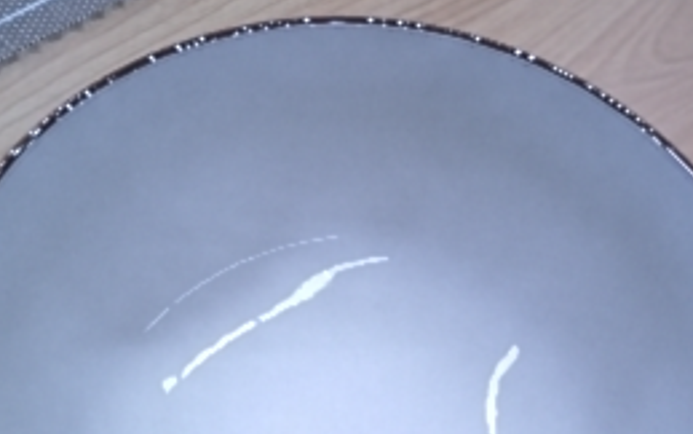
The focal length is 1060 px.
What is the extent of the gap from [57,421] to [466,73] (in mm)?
87

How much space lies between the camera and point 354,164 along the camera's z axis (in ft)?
0.637

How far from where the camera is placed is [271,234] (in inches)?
7.80

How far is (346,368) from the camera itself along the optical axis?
19.5 centimetres

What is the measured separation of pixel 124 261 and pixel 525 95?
0.240 feet

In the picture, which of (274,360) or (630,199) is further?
(274,360)

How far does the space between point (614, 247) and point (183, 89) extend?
76 millimetres

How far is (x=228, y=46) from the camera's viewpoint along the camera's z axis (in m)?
0.171

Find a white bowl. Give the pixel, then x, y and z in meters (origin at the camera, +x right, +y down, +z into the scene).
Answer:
[258,287], at (-0.016, 0.013, 0.198)

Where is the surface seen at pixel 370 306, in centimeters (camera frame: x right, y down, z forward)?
(0.5, 1.7, 20.0)

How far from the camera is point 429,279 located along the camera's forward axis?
20.0 centimetres

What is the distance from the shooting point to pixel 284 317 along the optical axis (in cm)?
19.8

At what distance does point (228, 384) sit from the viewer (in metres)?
0.191

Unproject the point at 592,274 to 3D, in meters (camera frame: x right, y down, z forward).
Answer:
(0.043, 0.010, 0.183)

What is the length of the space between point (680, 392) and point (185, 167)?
90mm

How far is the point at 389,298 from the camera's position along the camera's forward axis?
200 millimetres
